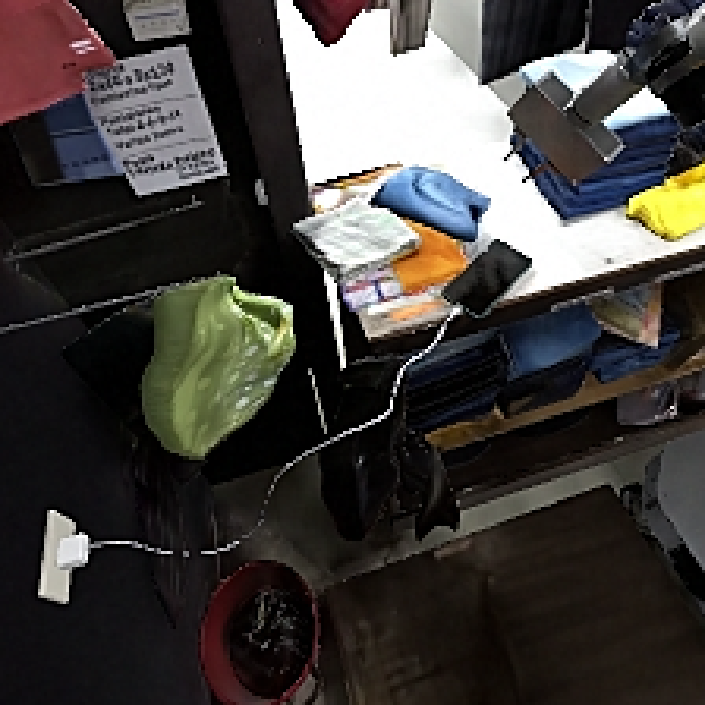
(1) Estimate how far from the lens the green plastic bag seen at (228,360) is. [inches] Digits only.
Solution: 30.1
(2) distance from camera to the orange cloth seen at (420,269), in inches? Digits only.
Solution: 32.6
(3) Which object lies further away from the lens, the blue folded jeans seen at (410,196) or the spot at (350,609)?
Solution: spot at (350,609)
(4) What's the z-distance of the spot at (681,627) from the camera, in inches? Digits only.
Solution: 61.3
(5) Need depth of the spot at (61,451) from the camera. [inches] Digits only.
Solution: 35.4
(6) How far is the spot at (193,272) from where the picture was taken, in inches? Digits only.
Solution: 40.9
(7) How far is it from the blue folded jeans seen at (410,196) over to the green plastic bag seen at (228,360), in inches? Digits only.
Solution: 17.0
